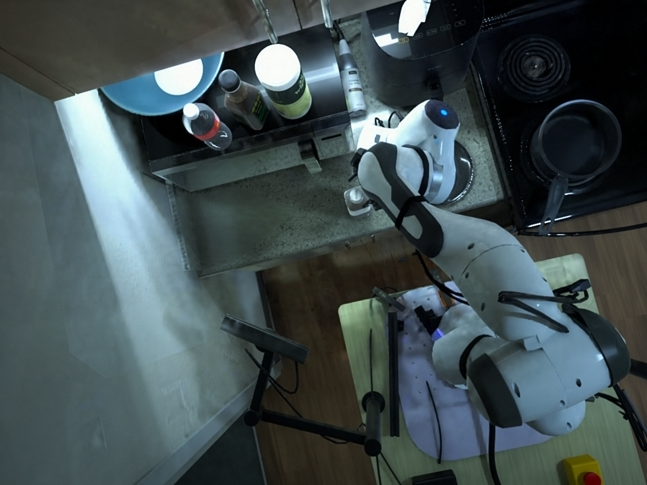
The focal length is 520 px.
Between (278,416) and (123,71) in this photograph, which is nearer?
(123,71)

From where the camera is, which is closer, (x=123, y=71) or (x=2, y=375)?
(x=2, y=375)

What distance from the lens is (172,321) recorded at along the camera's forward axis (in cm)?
121.2

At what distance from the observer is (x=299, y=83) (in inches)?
40.13

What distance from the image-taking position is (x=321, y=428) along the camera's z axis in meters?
1.09

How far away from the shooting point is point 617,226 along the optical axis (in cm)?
218.6

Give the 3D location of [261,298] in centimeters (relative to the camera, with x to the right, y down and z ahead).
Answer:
(-26.4, 23.9, 221.7)

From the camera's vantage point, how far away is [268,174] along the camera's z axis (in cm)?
146.7

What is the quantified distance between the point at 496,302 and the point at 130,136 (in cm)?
93.1

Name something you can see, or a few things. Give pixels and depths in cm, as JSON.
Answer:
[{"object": "brown tea bottle", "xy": [247, 96], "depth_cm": 104.4}, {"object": "clear bottle", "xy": [218, 133], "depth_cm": 109.3}, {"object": "grey saucepan", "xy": [569, 151], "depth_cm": 132.6}, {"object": "black appliance", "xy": [400, 98], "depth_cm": 136.8}]

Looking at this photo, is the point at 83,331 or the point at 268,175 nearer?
the point at 83,331

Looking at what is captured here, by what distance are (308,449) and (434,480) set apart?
1.00 meters

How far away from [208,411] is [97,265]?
0.54 meters

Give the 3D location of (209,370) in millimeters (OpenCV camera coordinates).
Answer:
(-303, 339, 1376)

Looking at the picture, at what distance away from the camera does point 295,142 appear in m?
1.20

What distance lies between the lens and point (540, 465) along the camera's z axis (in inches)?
54.12

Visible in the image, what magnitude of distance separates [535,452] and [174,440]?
36.74 inches

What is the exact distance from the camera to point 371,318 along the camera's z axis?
4.749ft
